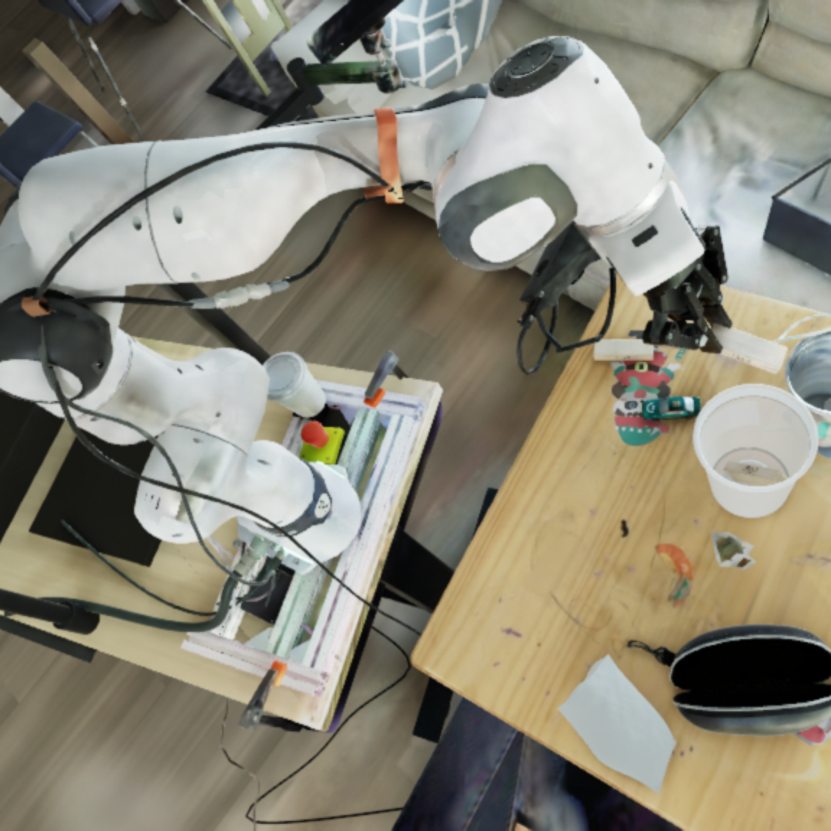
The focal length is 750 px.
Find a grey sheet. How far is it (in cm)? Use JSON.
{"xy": [635, 755], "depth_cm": 77.4}
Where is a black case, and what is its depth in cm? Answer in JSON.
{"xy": [785, 694], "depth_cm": 76.7}
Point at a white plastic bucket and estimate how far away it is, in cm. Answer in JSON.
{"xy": [724, 427], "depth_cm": 83.7}
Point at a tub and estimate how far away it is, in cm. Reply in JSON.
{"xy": [290, 370], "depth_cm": 127.4}
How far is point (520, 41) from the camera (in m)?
2.241
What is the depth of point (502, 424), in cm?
206.1
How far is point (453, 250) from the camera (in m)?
0.607
